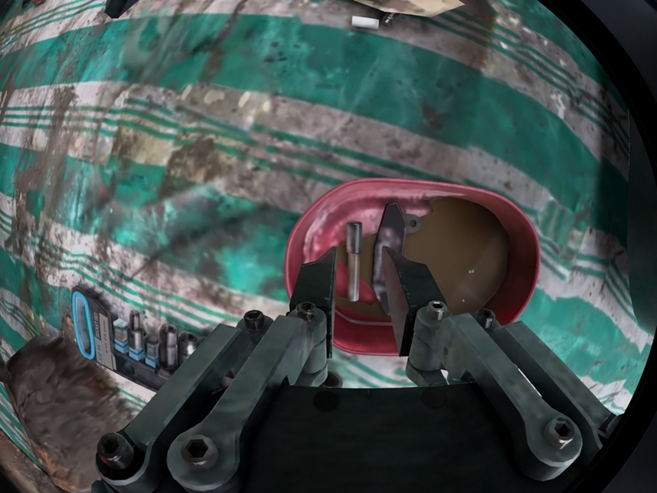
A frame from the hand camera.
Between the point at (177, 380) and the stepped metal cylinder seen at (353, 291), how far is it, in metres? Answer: I'd say 0.186 metres.
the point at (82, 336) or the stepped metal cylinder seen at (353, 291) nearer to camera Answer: The nearer one is the stepped metal cylinder seen at (353, 291).
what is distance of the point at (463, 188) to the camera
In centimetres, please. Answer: The camera is 17.7 centimetres from the point at (463, 188).
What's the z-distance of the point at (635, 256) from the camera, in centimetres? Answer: Around 15.2 centimetres.
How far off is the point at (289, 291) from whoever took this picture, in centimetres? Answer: Its depth is about 19.6 centimetres.
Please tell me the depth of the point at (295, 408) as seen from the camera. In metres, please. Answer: Its depth is about 0.045 metres.
